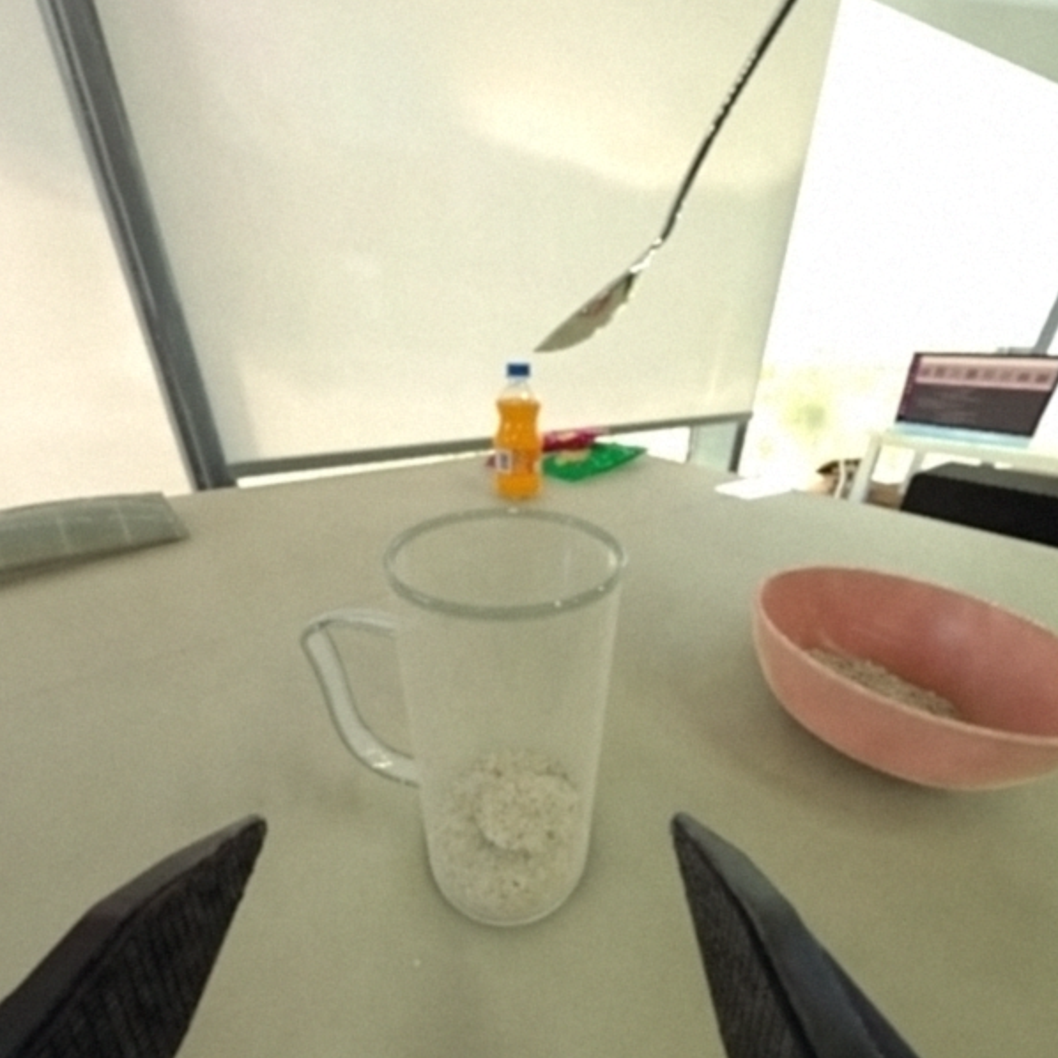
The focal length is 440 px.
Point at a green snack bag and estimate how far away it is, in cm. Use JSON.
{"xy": [602, 452], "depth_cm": 69.8}
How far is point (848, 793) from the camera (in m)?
0.19
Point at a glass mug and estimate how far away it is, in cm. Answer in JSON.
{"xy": [490, 740], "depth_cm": 10.8}
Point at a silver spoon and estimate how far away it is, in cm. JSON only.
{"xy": [581, 328], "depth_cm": 14.4}
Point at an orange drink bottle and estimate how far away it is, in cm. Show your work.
Position in the image: (526, 453)
Edge pixels: (518, 376), (518, 496)
Apparent size = 496 − 376 = 120 px
Real size ≈ 14.0 cm
Distance = focal length × real size / apparent size = 440 × 14.0 / 120 = 51.3 cm
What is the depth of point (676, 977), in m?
0.14
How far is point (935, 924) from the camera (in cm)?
15.0
